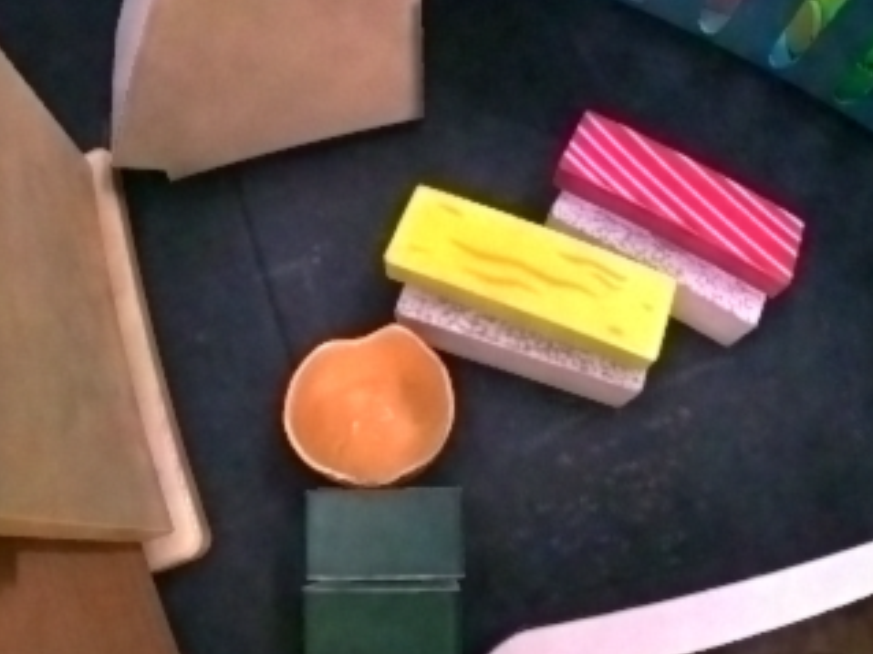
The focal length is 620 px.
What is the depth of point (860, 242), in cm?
19.7
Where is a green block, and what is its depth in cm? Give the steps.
Position in the image: (365, 545)
Endpoints: (307, 533), (461, 533)
Apparent size = 461 − 307 = 154 px
True size ≈ 3.5 cm
Distance from the camera = focal length × true size ÷ apparent size = 620 × 3.5 ÷ 154 = 14.1 cm
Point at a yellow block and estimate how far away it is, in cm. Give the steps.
Position in the image: (510, 272)
Endpoints: (397, 226), (664, 326)
Apparent size = √((664 − 397)² + (326 − 226)²) = 285 px
True size ≈ 7.4 cm
Distance from the camera = focal length × true size ÷ apparent size = 620 × 7.4 ÷ 285 = 16.1 cm
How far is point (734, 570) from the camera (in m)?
0.17
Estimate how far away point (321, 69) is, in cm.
16.9
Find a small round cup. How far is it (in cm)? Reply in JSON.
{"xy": [379, 387], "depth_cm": 18.0}
